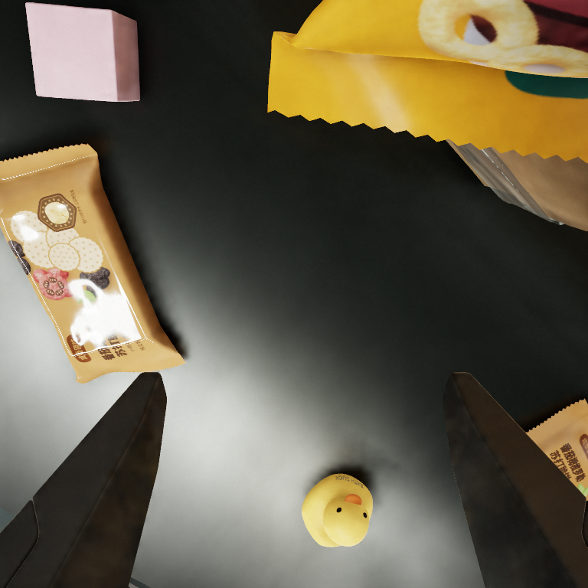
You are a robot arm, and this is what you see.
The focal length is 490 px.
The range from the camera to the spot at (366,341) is 29.4 centimeters.
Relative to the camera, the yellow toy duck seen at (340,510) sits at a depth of 30.0 centimeters.
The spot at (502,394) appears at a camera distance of 30.8 centimeters.
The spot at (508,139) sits 9.1 centimeters from the camera.
